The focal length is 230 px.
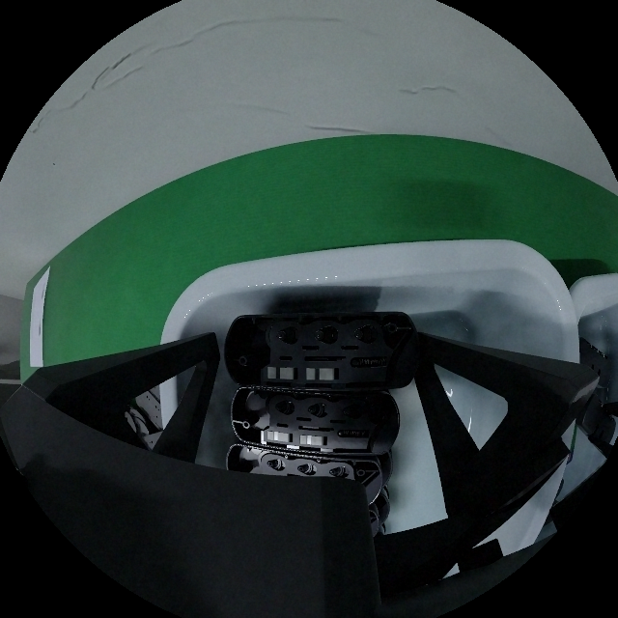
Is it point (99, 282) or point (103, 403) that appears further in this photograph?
point (99, 282)

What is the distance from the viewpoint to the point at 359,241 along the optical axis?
169 millimetres

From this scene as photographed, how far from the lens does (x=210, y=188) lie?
217 millimetres

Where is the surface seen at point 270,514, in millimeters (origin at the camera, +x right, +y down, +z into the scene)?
(-3, 18, 14)

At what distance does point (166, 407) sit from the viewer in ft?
0.308

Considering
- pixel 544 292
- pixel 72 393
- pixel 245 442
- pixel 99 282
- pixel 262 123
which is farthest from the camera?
pixel 99 282

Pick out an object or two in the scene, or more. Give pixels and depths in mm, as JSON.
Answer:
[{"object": "black housing", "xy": [356, 354], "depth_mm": 92}]

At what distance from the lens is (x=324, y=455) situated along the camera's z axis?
0.323 feet

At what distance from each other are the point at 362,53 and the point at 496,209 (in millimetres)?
176

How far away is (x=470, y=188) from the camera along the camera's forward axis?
0.508 ft

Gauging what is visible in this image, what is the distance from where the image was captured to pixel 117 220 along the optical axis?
0.864 ft

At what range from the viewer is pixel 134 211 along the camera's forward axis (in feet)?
0.825

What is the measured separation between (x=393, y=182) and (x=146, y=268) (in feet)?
0.905

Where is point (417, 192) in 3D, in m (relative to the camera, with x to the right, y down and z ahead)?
(0.093, -0.100, 0.165)

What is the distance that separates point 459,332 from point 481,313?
0.082ft

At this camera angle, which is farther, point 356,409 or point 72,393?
point 356,409

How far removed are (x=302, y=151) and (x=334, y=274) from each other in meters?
0.189

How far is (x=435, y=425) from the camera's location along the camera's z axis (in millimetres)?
72
